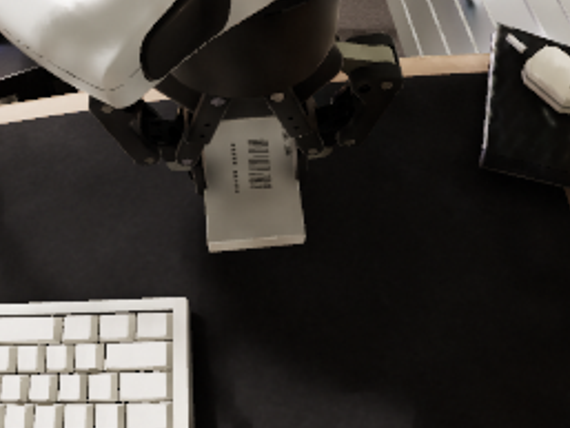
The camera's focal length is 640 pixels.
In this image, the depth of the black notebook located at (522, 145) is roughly 44.7 cm.
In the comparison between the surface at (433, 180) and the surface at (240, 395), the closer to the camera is the surface at (240, 395).
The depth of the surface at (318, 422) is 37.6 cm.
